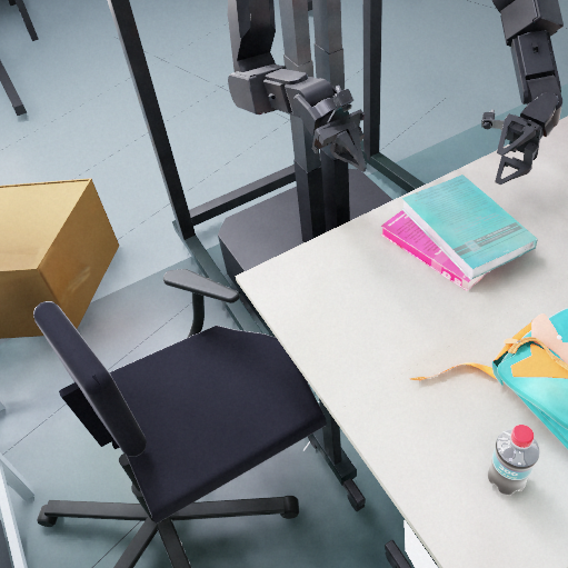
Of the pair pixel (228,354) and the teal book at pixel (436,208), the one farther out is pixel (228,354).
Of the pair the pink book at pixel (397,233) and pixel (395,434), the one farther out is the pink book at pixel (397,233).
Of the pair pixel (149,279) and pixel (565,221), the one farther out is pixel (149,279).
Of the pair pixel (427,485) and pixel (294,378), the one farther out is pixel (294,378).
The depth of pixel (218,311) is 7.5 feet.
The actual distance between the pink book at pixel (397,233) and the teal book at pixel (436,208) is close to 0.3 feet.
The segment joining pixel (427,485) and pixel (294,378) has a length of 1.7 feet.
